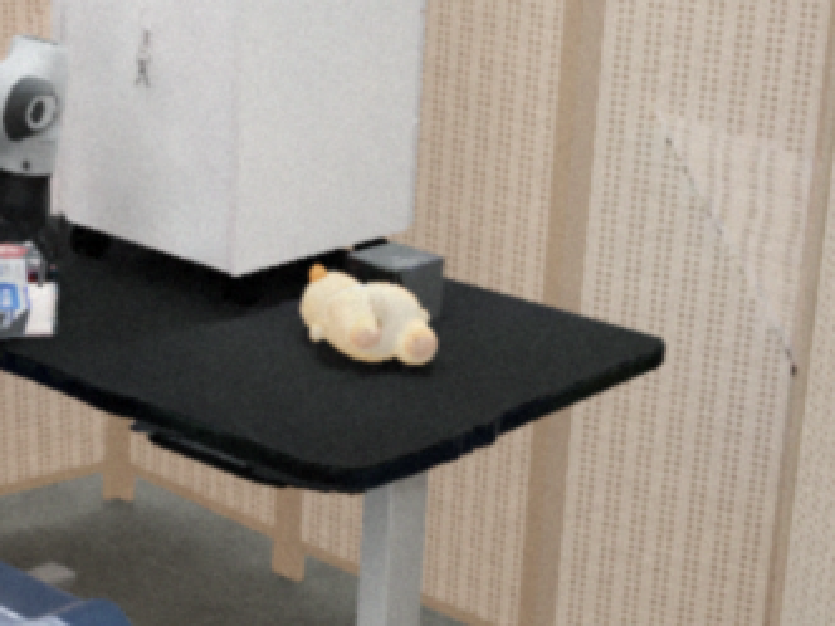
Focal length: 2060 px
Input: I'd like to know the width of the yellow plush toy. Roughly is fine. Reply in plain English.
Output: 10 centimeters or so.
